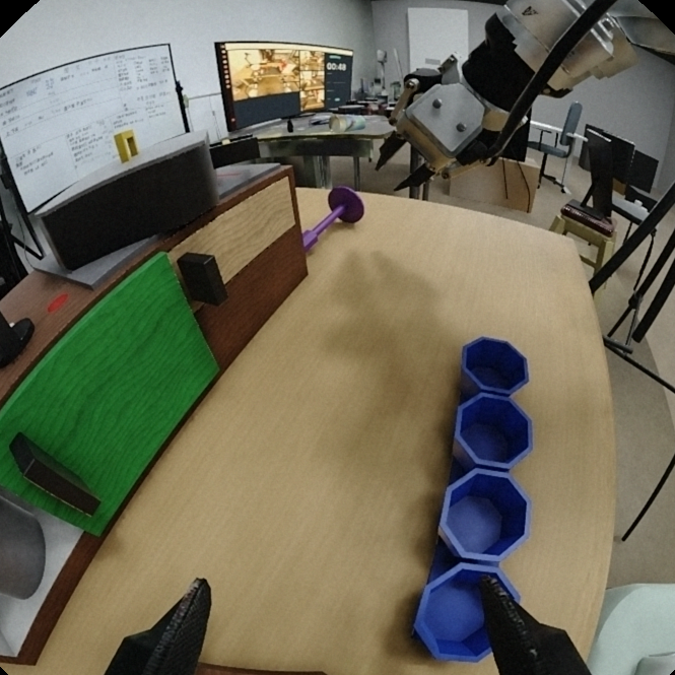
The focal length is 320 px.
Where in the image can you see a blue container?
(477, 544)

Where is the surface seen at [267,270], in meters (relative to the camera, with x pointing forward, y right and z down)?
(0.248, -0.056, -0.054)

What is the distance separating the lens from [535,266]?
310mm

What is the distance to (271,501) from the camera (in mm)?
159

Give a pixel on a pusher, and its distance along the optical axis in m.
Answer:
[342,196], 0.367 m

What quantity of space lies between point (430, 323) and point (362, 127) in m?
1.008

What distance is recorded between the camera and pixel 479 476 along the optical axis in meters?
0.137

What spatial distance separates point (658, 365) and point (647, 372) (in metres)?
0.976

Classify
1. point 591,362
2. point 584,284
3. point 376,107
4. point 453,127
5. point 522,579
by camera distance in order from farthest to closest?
point 376,107 → point 584,284 → point 591,362 → point 453,127 → point 522,579

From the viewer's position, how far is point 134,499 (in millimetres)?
157

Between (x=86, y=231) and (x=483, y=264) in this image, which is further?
(x=483, y=264)

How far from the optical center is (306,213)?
43.5cm

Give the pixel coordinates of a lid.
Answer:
(153, 158)

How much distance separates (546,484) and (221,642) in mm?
201

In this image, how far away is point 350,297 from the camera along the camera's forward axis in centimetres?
28.3

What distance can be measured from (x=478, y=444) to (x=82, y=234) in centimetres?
25.7

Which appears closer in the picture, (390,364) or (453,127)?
(453,127)

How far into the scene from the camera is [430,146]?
0.156 metres

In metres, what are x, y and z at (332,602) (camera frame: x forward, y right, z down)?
(0.117, -0.003, 0.128)

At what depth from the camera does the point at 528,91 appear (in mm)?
79
